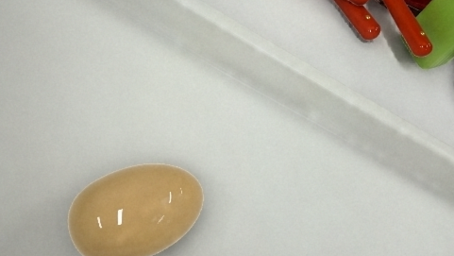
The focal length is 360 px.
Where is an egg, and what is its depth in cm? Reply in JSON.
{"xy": [126, 230], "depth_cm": 15.6}
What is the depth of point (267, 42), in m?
0.24
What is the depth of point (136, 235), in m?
0.16
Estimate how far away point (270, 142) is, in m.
0.24
